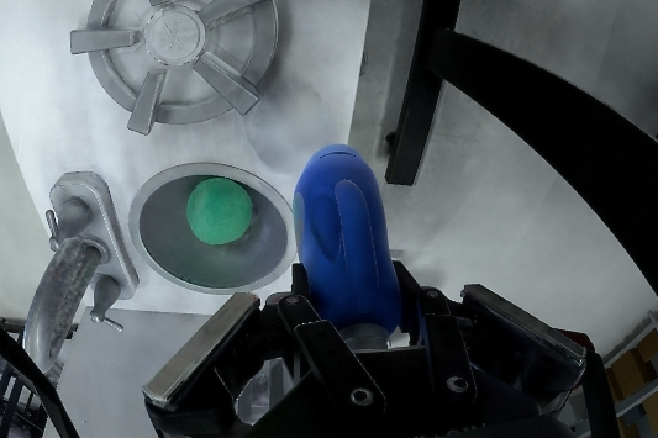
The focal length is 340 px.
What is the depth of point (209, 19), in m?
0.156
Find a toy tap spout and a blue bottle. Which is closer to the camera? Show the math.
Toy tap spout: pixel (68, 279), depth: about 17.7 cm
Blue bottle: pixel (333, 198), depth: about 15.5 cm
Depths: 15.5 < 17.7
Answer: blue bottle
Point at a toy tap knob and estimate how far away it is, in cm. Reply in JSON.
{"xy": [72, 216], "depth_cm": 23.8}
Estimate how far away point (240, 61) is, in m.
0.195
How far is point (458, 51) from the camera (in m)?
0.372
